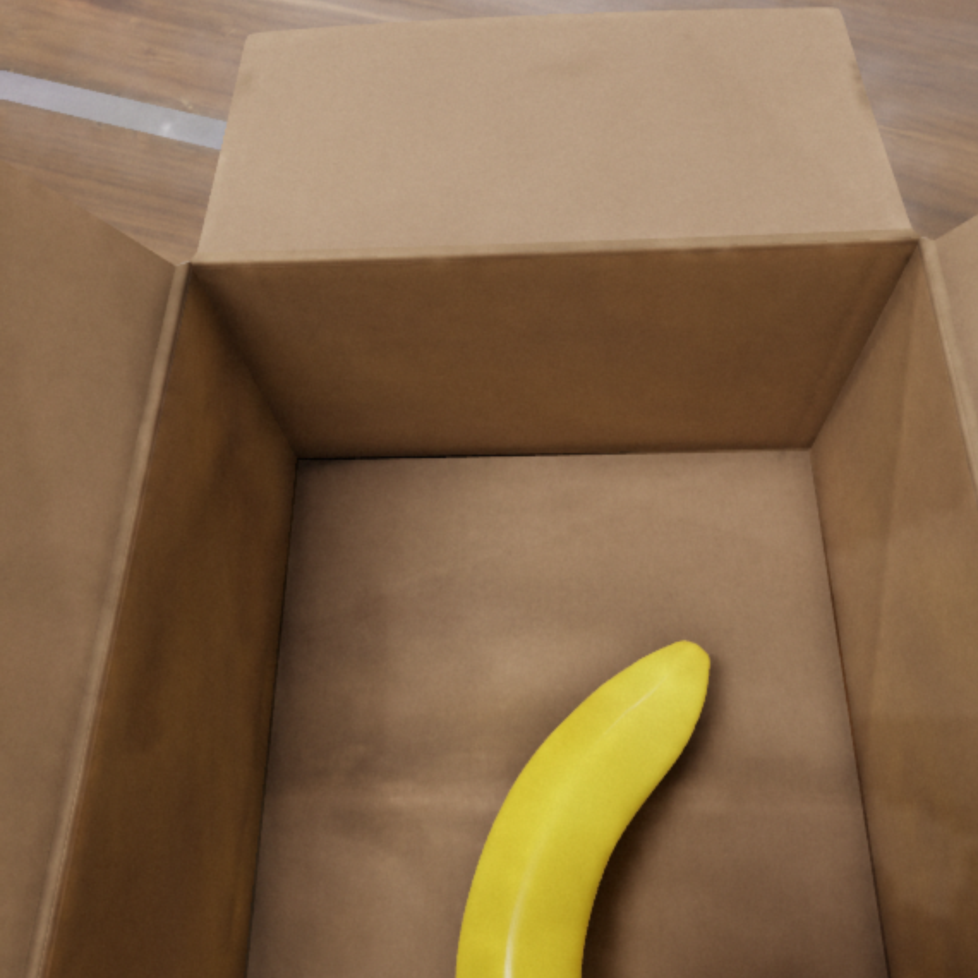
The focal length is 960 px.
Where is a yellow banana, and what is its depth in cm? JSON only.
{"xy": [541, 908], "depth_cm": 27.8}
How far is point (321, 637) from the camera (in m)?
0.35
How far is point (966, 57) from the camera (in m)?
0.48
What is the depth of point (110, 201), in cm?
44.9
